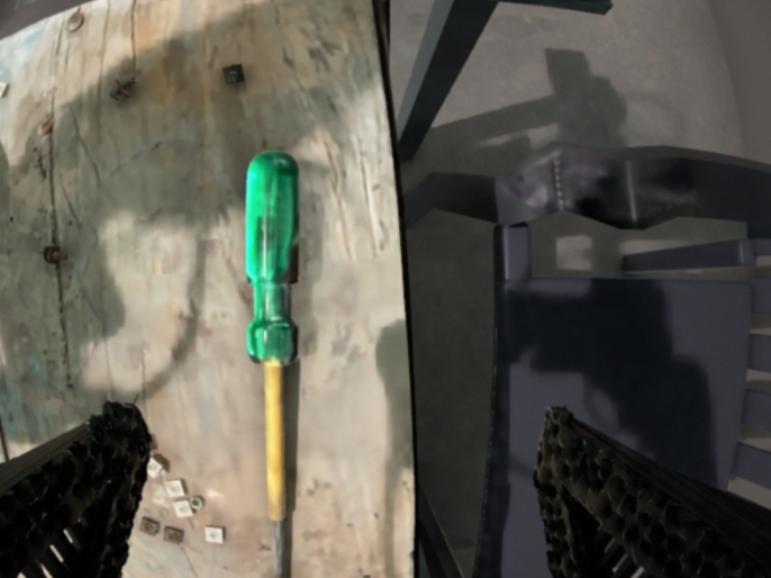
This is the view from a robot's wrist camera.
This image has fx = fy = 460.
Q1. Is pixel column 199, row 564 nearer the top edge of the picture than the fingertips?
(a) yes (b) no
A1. (b)

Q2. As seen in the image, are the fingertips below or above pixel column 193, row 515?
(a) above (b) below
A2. (a)

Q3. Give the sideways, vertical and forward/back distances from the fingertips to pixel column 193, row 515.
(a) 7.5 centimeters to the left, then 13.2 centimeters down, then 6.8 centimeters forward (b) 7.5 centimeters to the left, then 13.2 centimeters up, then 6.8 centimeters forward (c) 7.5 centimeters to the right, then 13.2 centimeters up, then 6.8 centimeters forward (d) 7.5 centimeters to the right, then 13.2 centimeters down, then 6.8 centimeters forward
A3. (a)

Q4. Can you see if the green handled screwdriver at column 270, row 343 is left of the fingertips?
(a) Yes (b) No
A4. (a)

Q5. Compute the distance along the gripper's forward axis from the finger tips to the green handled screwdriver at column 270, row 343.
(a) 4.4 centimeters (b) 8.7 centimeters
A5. (b)

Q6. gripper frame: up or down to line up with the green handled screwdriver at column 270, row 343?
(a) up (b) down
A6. (b)

